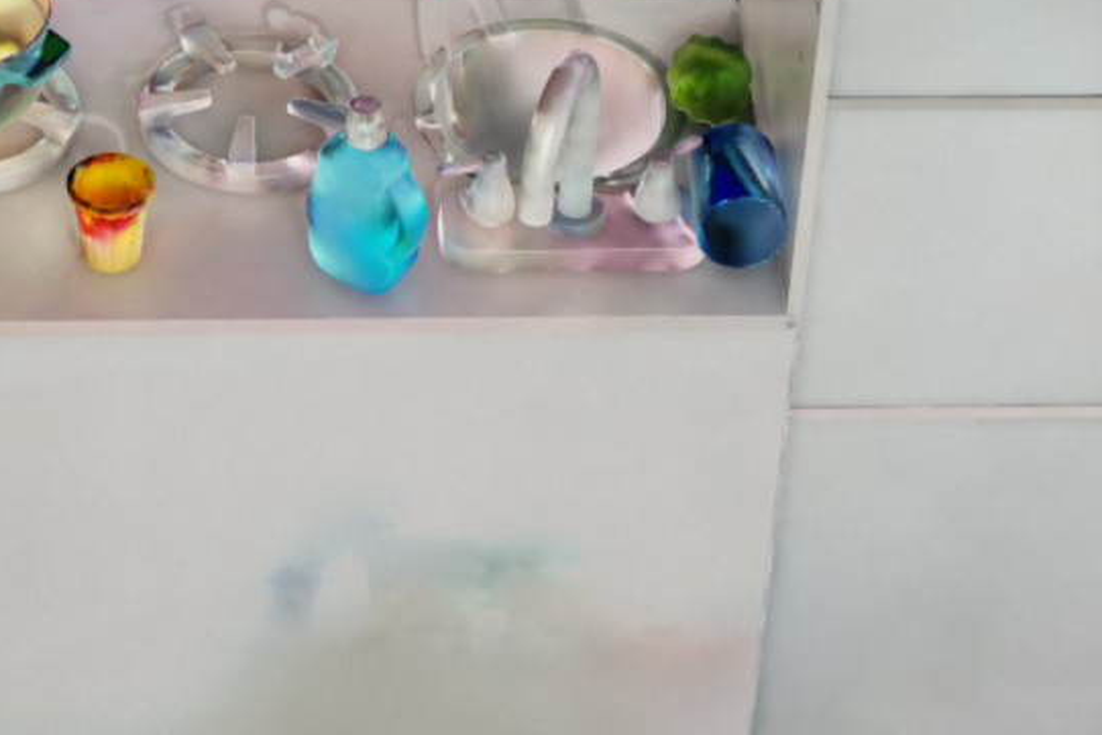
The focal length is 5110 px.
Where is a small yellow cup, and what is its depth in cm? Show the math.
Position in the image: (102, 212)
Opposite edges: (112, 152), (112, 272)
Size in the image = 272 - 152 = 120 px
True size ≈ 7.0 cm
Depth = focal length × true size / size in the image = 5110 × 7.0 / 120 = 298.1 cm
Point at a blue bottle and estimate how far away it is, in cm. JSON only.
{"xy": [381, 224], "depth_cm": 294.0}
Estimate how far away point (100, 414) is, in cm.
299.8
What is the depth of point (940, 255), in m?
2.975
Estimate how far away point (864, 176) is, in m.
2.933
